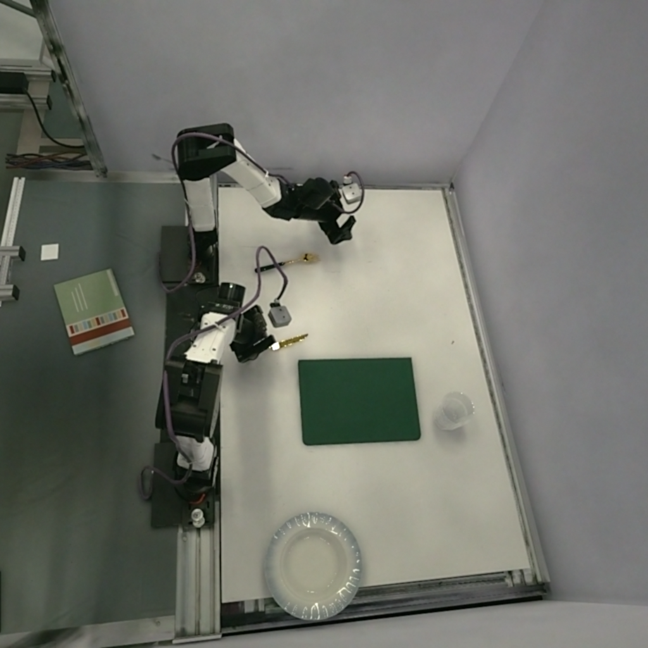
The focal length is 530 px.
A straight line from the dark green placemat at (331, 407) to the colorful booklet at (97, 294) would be 67 centimeters long.
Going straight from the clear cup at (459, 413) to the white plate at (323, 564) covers 49 centimeters.
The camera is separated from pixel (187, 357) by 87 centimeters.
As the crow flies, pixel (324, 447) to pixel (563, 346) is 59 centimeters.
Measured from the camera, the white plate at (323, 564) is 115 centimeters away.
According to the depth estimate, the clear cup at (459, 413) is 133 centimeters from the camera.
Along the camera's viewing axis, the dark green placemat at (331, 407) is 130 centimeters out.
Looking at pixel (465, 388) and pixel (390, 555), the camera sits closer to pixel (390, 555).
